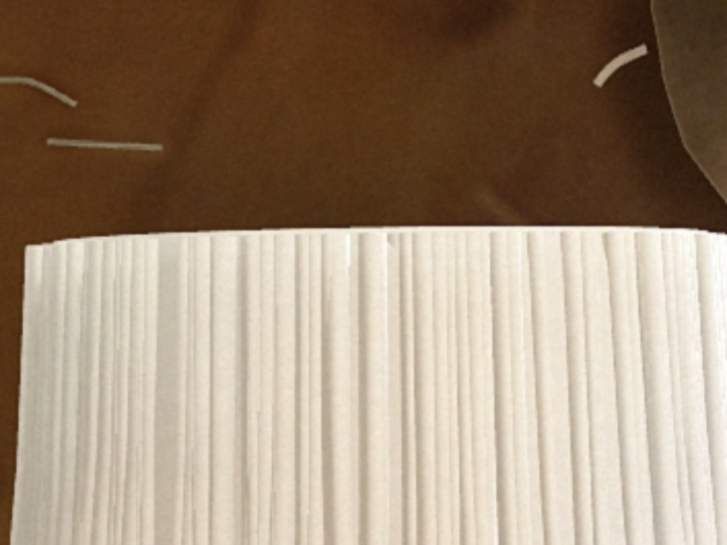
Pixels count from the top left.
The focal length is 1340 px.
> Nearer to camera: point x=678, y=309, or point x=312, y=29?
Point x=678, y=309.
> Depth ordering question: point x=688, y=89 in front of point x=215, y=515 relative to the camera? Reply YES or NO.
NO.
> the depth at point x=229, y=7 (centimetres)?
23.4 cm.
> Give me the range from the camera to point x=365, y=270. Answer in centimetres.
9.5 cm.
> Guess how far point x=658, y=91 is from the lens. Answer in centimetres.
22.6 cm.
